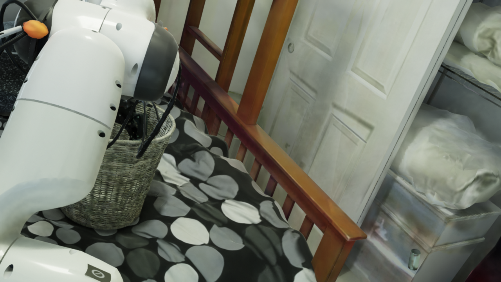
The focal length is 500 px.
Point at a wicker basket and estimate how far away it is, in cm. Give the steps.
Location: (151, 165)
Edges: (87, 227), (174, 119)
Size in the image = sqrt((174 - 87)^2 + (227 - 119)^2) = 139 px
Actual size: about 33.3 cm
Depth = focal length * actual size / size in the image = 500 * 33.3 / 139 = 119.8 cm
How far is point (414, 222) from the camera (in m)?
2.347
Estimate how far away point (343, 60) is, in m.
2.413
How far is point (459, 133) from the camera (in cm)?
229.5
